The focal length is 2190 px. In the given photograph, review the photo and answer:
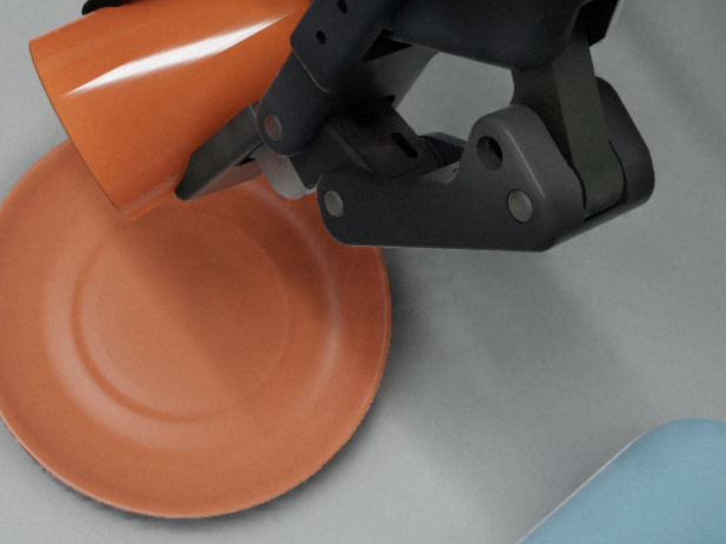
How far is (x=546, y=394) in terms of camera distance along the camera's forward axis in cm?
52.4

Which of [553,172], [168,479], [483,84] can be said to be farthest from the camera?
[483,84]

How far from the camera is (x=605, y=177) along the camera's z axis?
0.36m

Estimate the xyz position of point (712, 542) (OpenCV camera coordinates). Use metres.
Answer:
(0.066, 0.051, 0.415)

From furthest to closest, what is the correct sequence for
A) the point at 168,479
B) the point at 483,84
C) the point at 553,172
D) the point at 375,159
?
the point at 483,84
the point at 168,479
the point at 375,159
the point at 553,172

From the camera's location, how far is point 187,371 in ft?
1.68

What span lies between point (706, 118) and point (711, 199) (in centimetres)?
2.1

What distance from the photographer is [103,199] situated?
20.46 inches

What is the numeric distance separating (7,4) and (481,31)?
0.698 feet

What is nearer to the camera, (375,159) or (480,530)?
(375,159)

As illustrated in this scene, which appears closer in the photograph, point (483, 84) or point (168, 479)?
point (168, 479)

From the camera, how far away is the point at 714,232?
54.0cm

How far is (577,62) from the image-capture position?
35.4 centimetres

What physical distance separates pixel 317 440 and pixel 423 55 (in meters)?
0.14

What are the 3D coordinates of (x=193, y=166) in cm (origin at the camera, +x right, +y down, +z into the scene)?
(-3.3, -2.0, 42.3)

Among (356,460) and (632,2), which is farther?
(632,2)

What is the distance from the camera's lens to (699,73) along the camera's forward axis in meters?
0.55

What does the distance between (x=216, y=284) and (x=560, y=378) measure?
0.09 metres

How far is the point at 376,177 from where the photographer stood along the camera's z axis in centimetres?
38.3

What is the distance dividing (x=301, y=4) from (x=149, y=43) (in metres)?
0.03

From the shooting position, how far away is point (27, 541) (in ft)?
1.64

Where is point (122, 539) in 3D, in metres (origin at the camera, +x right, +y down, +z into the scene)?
(-0.055, 0.062, 0.503)

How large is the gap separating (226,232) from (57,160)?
1.70 inches
